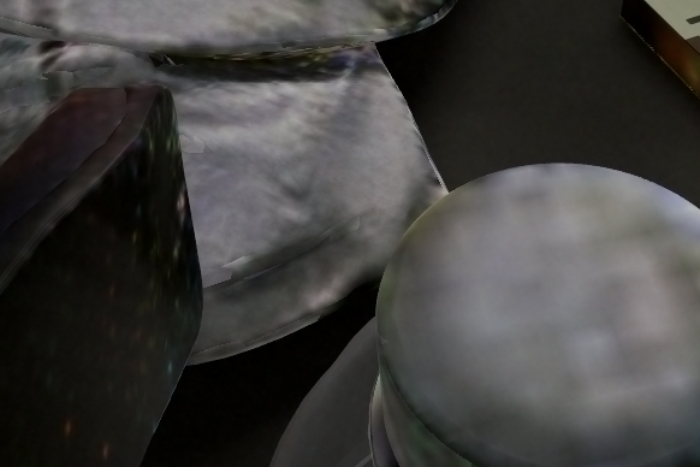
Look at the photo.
To face the point at (331, 196) head-on, the hand should translate 2 inches to the left and 4 inches down.
Measured left/right from the fingertips, the point at (155, 61) sits 4 inches to the left.
In the photo, the point at (353, 143) is found to the left of the gripper.
Measured along the approach axis, the fingertips are short of the point at (155, 61) by 9 inches.
